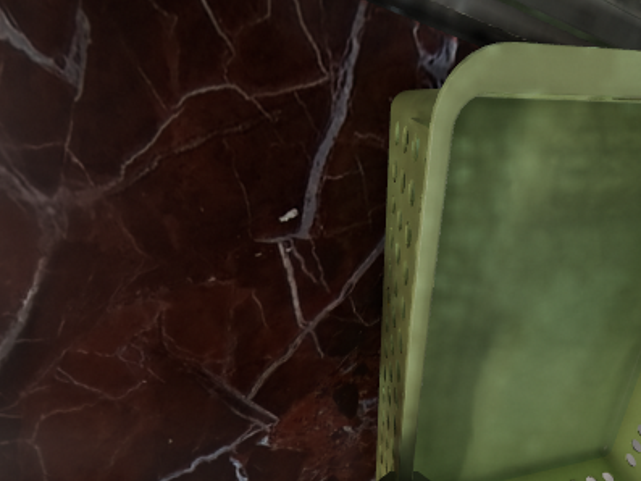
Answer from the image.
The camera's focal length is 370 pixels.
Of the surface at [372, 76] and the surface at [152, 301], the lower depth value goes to the surface at [372, 76].
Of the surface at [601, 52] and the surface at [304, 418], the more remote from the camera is the surface at [304, 418].
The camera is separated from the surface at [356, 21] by 145 millimetres.
